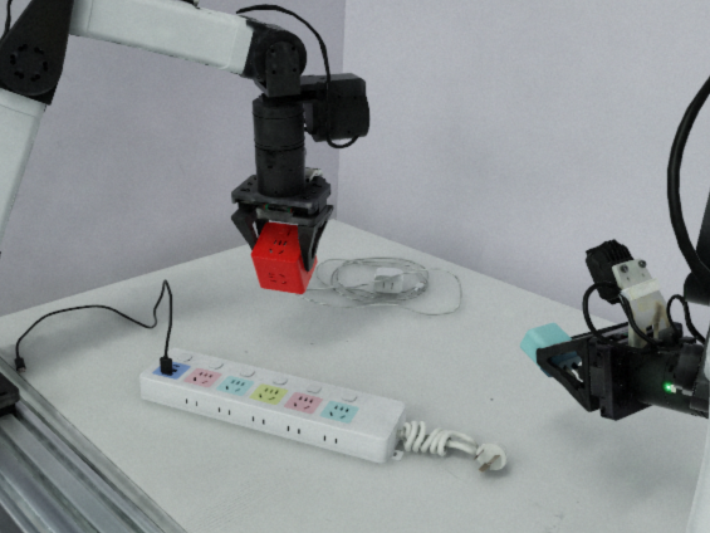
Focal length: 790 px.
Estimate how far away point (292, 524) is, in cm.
73.5
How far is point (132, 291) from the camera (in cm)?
121.1
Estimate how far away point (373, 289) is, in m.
1.22
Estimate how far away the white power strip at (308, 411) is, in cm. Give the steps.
Actual span ≈ 41.2 cm
Endpoints: (143, 370), (506, 461)
Span in pixels = √((506 − 143)² + (461 − 370)²) = 374 px
Depth = focal length × actual span ÷ span in pixels = 790 × 41.2 ÷ 374 = 87.0 cm
